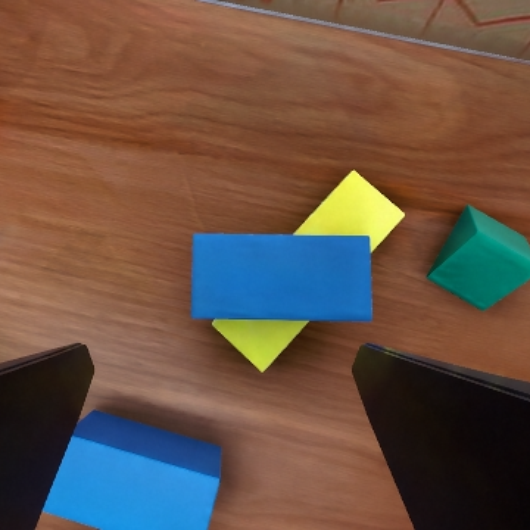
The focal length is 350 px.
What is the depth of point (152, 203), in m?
0.17
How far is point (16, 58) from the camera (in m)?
0.17
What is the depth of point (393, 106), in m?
0.17
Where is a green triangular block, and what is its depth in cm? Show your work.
Pixel: (492, 262)
Edges: (467, 301), (509, 228)
Span in pixels = sqrt((509 - 467)**2 + (301 - 228)**2) = 84 px
Actual span ~ 3.7 cm
Distance = focal length * actual span / span in pixels = 350 * 3.7 / 84 = 15.4 cm
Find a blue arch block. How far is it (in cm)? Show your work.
Pixel: (304, 280)
Edges: (191, 275), (370, 279)
Span in pixels = sqrt((370 - 191)**2 + (279 - 275)**2) = 179 px
Actual span ~ 6.0 cm
Distance = focal length * actual span / span in pixels = 350 * 6.0 / 179 = 11.7 cm
